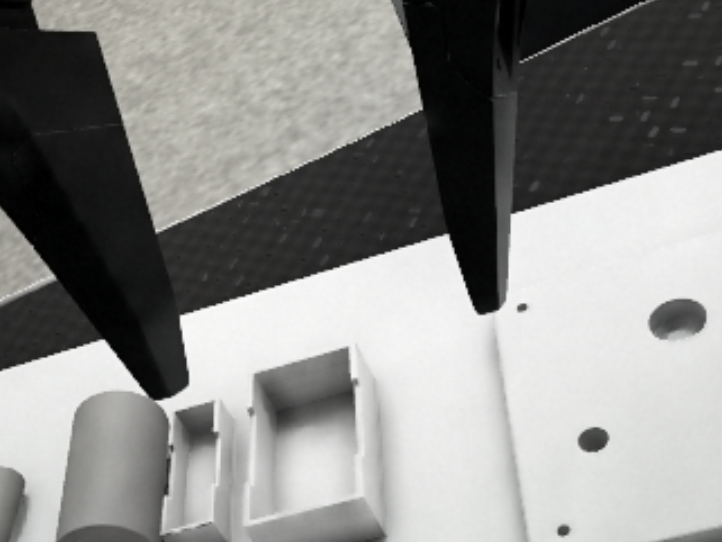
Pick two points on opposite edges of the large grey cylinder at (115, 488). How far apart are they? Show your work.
Physical size ≈ 3.3 cm
Edge pixels: (63, 481), (164, 496)
Apparent size = √((164 − 63)² + (496 − 481)²) = 102 px
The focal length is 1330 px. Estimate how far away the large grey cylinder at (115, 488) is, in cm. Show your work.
Depth = focal length × physical size ÷ apparent size = 1330 × 3.3 ÷ 102 = 43.0 cm
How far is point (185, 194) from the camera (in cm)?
204.0
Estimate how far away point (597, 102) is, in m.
0.51
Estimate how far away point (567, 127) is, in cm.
50.8
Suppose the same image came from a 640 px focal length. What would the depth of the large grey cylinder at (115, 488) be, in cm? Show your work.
Depth = focal length × physical size ÷ apparent size = 640 × 3.3 ÷ 102 = 20.7 cm
